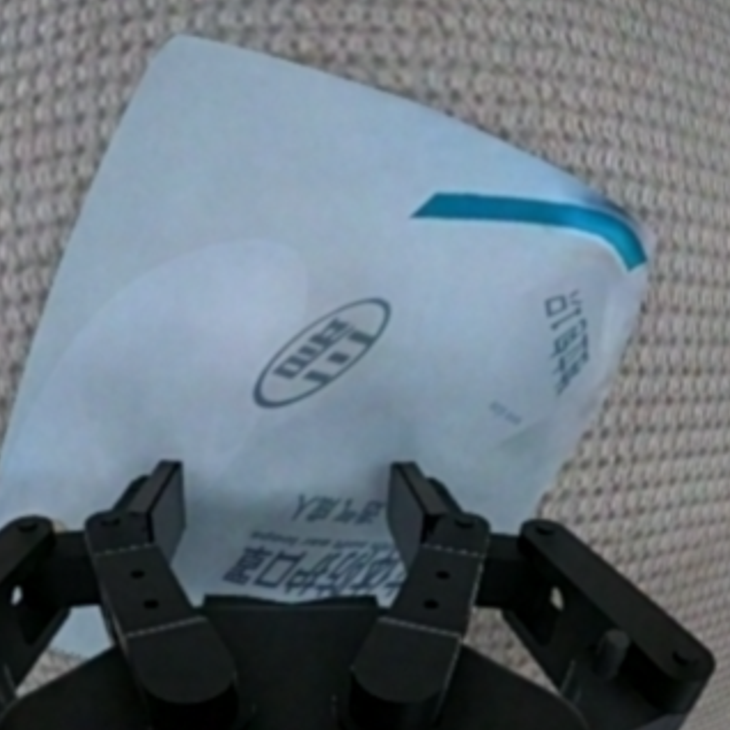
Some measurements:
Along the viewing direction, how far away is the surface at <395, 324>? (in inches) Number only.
5.8
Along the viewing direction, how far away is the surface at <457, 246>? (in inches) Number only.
5.8
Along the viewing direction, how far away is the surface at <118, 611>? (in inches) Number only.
2.5
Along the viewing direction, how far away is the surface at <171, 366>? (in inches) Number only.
5.4
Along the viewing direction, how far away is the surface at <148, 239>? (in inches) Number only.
5.3
